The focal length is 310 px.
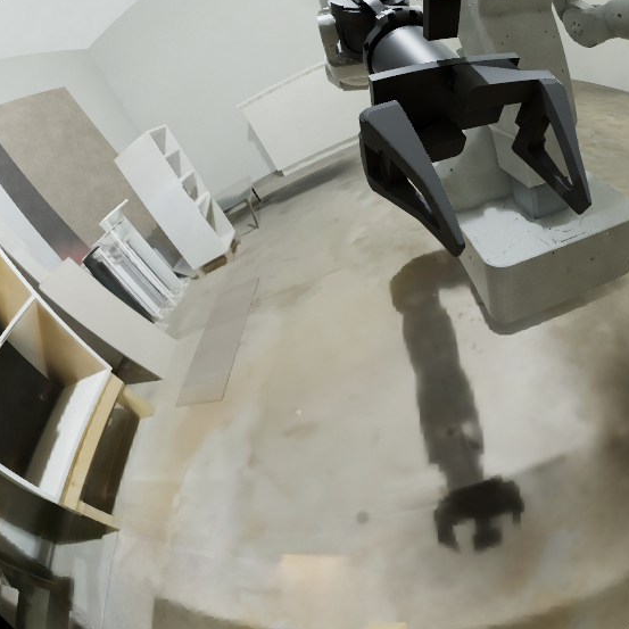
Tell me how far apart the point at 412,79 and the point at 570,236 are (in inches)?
25.50

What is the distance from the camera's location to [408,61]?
13.6 cm

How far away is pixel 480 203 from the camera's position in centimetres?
73.7

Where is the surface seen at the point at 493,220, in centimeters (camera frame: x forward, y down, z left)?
(67.6, -23.9, -45.7)

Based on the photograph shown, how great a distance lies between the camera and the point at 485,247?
627 mm

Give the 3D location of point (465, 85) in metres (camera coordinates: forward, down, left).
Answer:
(0.118, -0.120, -0.080)

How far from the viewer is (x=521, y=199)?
637 mm

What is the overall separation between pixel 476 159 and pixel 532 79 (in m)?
0.69

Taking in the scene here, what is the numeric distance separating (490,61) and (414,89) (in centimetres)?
5.3

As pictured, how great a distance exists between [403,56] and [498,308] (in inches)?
26.35

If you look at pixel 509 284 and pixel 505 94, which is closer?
pixel 505 94

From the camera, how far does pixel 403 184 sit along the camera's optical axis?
6.48 inches

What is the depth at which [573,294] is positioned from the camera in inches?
23.47

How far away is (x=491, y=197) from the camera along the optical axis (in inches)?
28.39

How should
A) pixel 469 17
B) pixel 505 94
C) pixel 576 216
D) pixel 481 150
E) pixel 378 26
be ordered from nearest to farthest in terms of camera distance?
pixel 505 94 < pixel 378 26 < pixel 469 17 < pixel 576 216 < pixel 481 150

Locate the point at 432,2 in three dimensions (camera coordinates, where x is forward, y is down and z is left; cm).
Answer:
(8.9, -15.5, -5.8)

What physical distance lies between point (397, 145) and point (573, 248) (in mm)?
670

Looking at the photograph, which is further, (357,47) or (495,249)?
(495,249)

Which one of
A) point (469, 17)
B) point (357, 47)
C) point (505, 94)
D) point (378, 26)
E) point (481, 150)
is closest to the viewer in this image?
point (505, 94)

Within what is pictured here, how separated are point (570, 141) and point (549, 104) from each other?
0.98 inches

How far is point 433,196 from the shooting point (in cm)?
12.5

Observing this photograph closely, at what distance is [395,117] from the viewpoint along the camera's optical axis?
0.391ft

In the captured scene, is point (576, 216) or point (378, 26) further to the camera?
point (576, 216)
